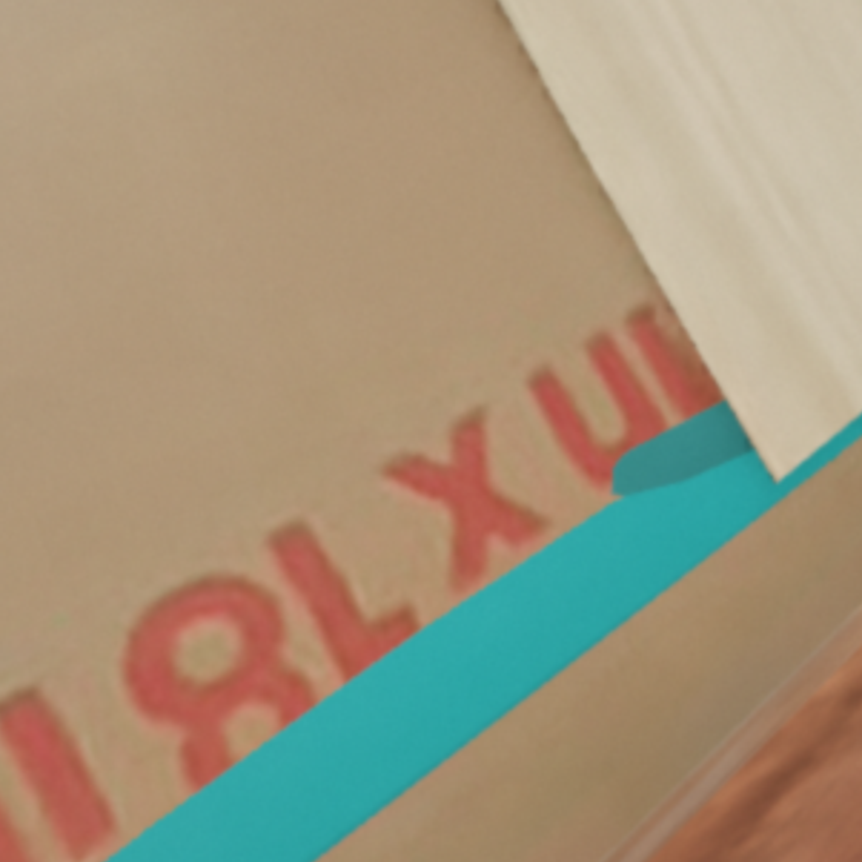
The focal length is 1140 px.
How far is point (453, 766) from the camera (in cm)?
17.3
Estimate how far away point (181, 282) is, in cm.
16.9
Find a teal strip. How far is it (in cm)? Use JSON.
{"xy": [176, 860], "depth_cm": 15.2}
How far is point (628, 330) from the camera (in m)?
0.206
